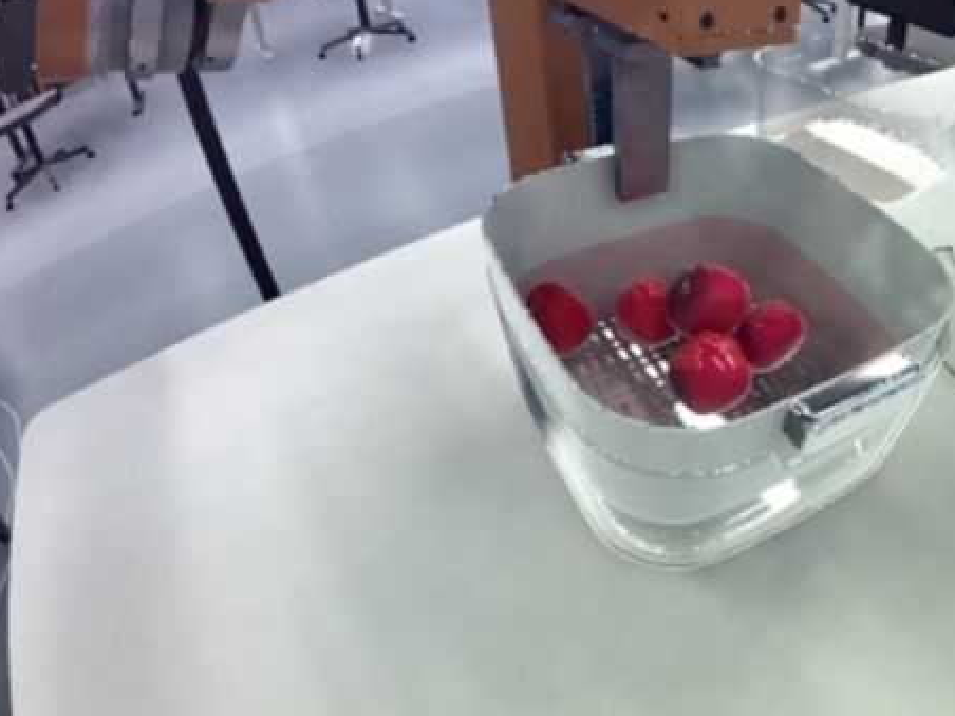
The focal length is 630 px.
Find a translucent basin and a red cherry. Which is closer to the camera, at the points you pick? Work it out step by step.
Translucent basin: pixel (727, 520), depth ≈ 19.2 cm
Red cherry: pixel (704, 286), depth ≈ 23.2 cm
Compare the depths: 19.2 < 23.2
Closer to the camera: translucent basin
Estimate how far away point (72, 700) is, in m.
0.179
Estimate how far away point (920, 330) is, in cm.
21.2
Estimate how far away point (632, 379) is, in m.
0.259
